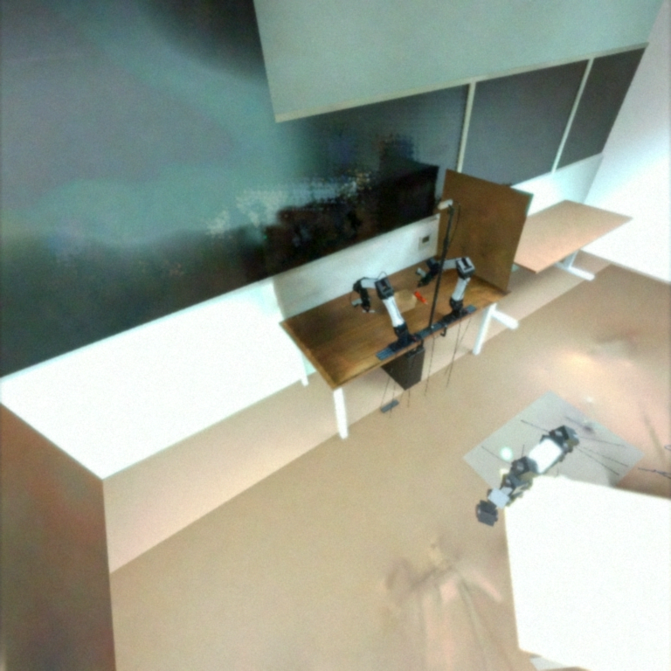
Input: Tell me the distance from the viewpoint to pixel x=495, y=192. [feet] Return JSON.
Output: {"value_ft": 7.5}
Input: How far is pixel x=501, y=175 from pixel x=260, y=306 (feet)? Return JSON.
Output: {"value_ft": 8.4}
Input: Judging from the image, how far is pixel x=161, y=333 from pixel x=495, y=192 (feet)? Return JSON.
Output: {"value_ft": 8.1}
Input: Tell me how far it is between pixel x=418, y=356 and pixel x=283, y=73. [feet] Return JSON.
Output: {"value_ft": 6.8}
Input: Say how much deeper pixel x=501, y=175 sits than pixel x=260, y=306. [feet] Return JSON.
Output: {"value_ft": 2.1}
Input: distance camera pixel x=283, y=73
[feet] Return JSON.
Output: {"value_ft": 5.6}
